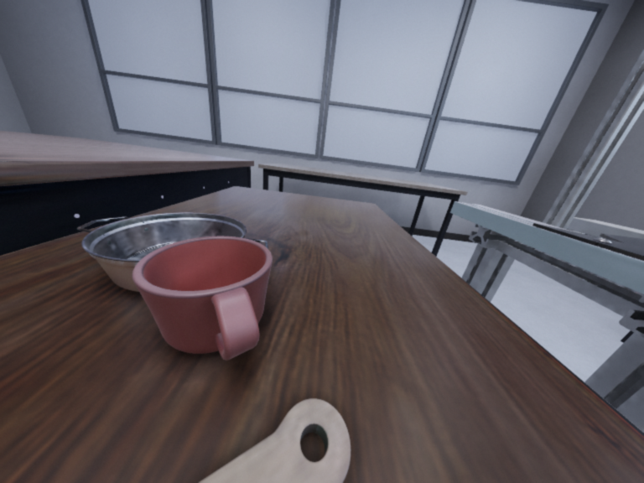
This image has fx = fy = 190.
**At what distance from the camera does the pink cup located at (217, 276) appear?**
12.9 cm

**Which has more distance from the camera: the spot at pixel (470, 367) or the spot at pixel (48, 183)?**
The spot at pixel (48, 183)

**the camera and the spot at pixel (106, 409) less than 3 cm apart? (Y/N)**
N

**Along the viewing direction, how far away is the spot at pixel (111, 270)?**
11.7 cm

